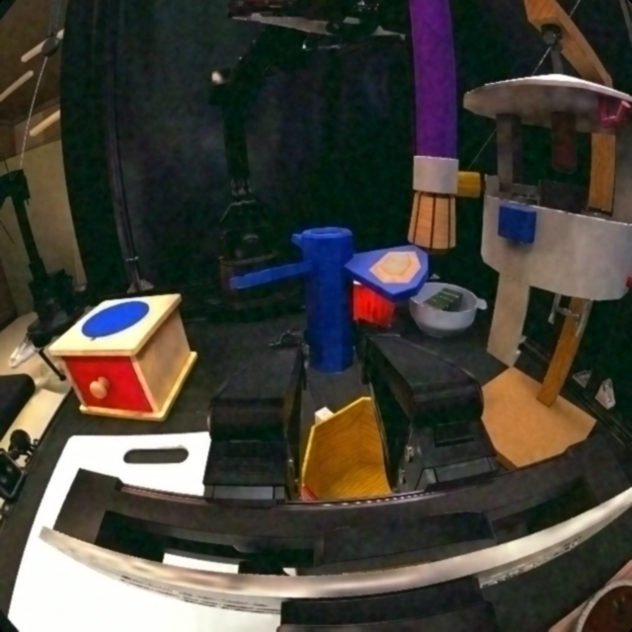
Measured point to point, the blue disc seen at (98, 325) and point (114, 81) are 62.1 cm apart.
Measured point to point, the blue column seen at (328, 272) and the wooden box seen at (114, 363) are 31.0 cm apart.
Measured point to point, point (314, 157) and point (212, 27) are 44.6 cm apart.
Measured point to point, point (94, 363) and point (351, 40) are 42.5 cm apart.
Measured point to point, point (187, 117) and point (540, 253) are 76.1 cm apart.
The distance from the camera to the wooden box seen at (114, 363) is 29.9 cm.
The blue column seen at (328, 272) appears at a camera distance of 11.6 cm.
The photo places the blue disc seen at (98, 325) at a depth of 32.7 cm.
